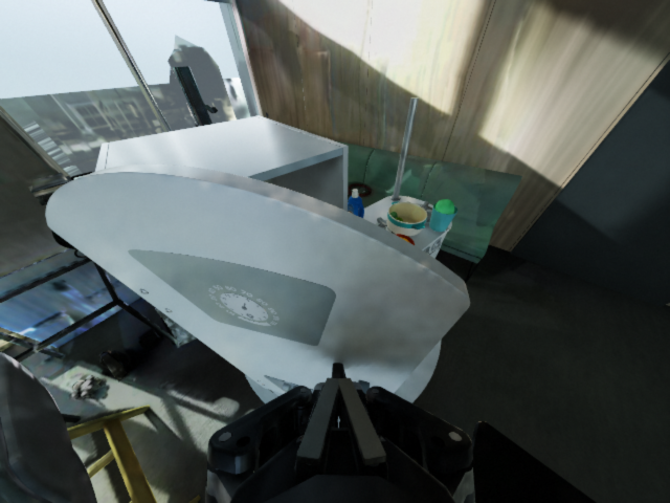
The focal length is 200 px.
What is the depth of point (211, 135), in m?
0.31
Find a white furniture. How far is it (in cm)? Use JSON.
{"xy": [381, 301], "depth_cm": 9.4}
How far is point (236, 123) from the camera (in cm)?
36.9
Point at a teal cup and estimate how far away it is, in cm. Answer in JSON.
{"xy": [438, 222], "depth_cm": 67.0}
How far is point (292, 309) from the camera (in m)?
0.12
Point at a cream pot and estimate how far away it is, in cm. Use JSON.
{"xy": [416, 213], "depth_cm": 69.4}
